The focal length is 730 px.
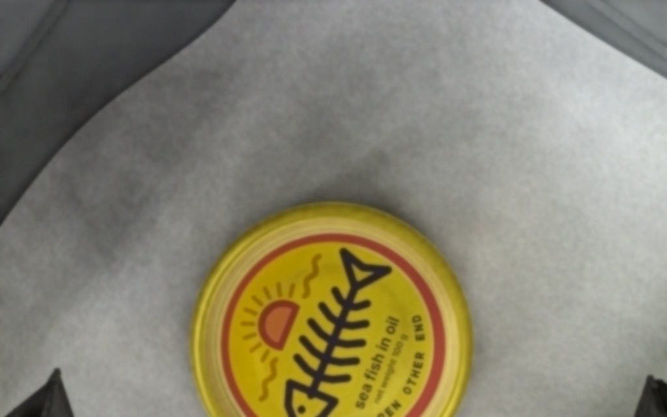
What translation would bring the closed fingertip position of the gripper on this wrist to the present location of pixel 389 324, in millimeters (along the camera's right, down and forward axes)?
(12, 5, 65)

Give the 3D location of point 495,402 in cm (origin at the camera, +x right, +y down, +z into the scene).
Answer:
(4.9, 5.9, 22.3)

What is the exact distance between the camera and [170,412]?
0.222m

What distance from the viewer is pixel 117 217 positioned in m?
0.223

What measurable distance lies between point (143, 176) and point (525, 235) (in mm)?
118

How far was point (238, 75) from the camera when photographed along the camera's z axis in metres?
0.224

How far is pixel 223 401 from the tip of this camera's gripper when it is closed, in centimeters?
7.5

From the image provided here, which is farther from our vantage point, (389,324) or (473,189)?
(473,189)

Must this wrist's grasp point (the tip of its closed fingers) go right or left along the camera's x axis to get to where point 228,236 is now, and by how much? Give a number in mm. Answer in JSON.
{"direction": "left", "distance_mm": 34}

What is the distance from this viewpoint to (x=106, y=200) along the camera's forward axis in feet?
0.733

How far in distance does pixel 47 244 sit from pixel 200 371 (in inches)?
2.76

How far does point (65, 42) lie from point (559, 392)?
0.185 meters

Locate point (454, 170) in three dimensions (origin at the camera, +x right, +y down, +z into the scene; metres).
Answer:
(0.037, -0.012, 0.224)

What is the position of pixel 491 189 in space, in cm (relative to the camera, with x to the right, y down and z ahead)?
(4.8, -0.6, 22.4)

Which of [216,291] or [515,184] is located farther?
[515,184]

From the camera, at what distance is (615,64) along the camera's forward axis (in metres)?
0.224

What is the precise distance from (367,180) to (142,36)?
8.2cm

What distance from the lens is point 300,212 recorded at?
0.189 metres

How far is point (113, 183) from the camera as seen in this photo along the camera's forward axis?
0.733ft

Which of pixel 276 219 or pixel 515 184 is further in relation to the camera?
pixel 515 184

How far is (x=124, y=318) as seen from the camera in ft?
0.730

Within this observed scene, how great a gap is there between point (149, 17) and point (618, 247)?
16.0cm

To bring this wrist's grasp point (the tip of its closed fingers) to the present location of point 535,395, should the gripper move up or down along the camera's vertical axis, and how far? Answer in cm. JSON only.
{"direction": "down", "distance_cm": 3.2}

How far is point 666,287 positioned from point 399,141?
0.093m

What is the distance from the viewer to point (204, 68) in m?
0.224
